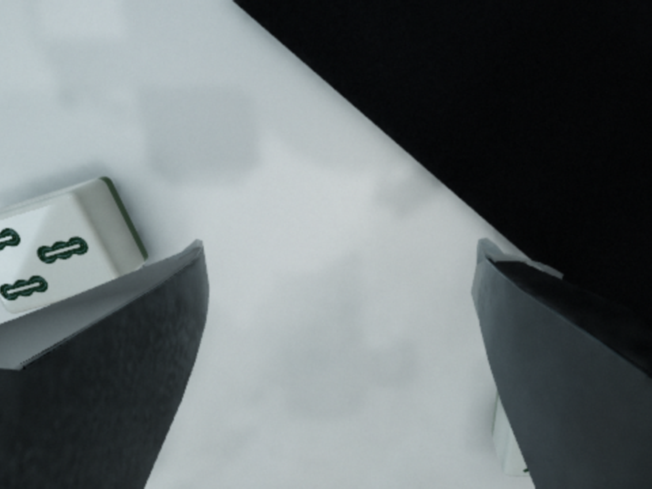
distant one of the surface at 193,118, the surface at 330,348 = the surface at 330,348
distant one of the surface at 141,409, the surface at 417,147 = the surface at 417,147
camera depth of the surface at 166,170 = 6.4 in
camera range to the surface at 448,338 = 6.9 in
straight-line distance the surface at 330,348 to the surface at 448,338 = 1.8 in
the surface at 243,219 camera range = 6.6 in
